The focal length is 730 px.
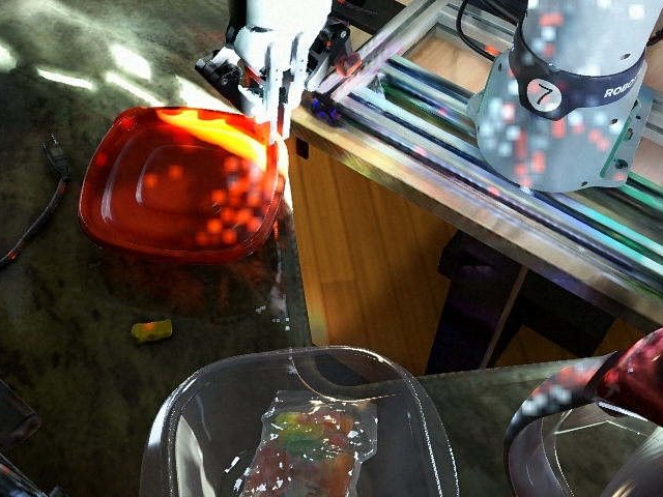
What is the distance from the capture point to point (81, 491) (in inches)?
19.02

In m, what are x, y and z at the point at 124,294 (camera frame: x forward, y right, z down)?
(0.575, -0.162, 0.036)

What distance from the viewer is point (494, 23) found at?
0.910 metres

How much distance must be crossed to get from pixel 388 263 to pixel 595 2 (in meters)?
1.166

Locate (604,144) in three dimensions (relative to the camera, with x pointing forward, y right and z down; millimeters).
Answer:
(709, 265, -101)

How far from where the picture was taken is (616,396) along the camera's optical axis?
0.890ft

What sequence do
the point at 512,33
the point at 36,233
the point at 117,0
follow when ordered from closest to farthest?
the point at 36,233 → the point at 117,0 → the point at 512,33

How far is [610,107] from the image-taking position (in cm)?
68.1

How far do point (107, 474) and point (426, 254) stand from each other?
1.317m

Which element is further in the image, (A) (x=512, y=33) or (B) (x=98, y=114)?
(A) (x=512, y=33)

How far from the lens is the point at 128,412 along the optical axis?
1.695ft

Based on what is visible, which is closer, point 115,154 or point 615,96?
point 115,154

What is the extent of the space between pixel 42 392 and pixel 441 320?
0.600 meters

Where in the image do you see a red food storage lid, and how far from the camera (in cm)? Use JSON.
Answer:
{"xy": [164, 169], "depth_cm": 59.5}

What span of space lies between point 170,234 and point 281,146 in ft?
0.396

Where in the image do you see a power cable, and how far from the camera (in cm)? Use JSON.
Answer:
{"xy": [62, 172], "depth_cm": 62.9}

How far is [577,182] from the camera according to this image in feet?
2.436

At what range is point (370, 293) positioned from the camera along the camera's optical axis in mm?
1673

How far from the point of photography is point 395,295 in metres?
1.672
